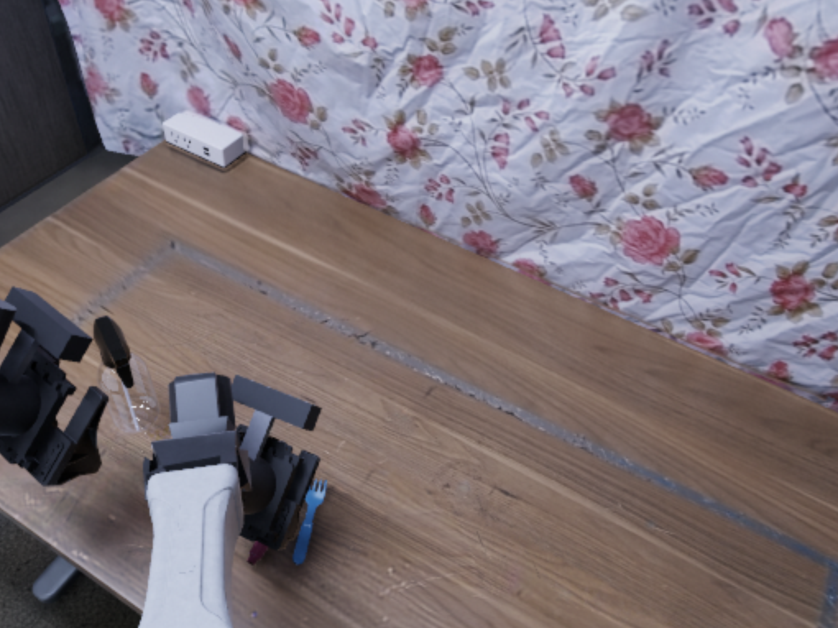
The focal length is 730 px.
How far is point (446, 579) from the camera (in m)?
0.833
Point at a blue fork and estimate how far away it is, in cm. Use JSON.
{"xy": [313, 498], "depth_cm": 88.8}
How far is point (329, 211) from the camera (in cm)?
125.5
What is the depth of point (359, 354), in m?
1.047
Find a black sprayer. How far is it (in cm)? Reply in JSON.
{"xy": [120, 355], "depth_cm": 78.9}
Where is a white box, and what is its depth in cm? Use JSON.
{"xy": [179, 127], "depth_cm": 132.3}
